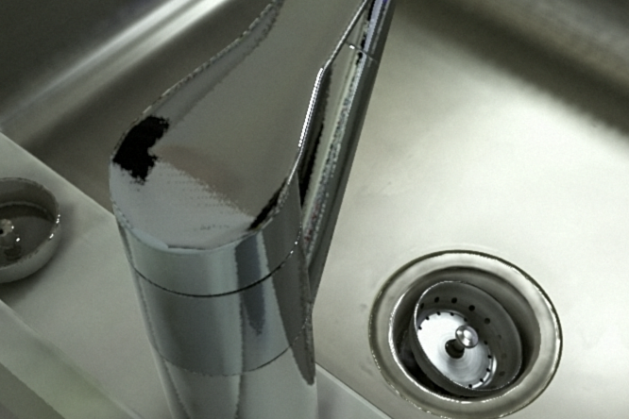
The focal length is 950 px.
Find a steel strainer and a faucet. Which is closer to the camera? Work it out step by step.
Steel strainer: at (461, 351), depth ≈ 62.6 cm
Faucet: at (208, 159), depth ≈ 25.8 cm
Comparison: 25.8 < 62.6
Answer: faucet
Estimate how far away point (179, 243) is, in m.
0.248
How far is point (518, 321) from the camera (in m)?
0.638
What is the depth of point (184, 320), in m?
0.274
